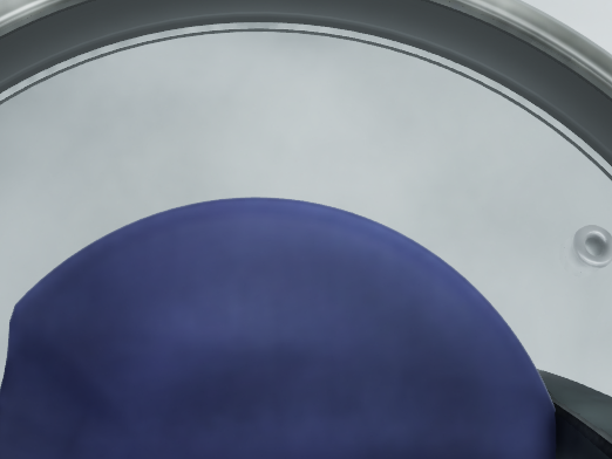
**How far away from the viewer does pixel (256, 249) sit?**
approx. 0.092m

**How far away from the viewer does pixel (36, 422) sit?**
approx. 0.091m

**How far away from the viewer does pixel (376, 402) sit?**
approx. 0.092m

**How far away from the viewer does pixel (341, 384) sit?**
approx. 0.093m

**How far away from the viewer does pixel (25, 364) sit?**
approx. 0.090m

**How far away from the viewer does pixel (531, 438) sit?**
approx. 0.088m

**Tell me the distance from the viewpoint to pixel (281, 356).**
approx. 0.093m

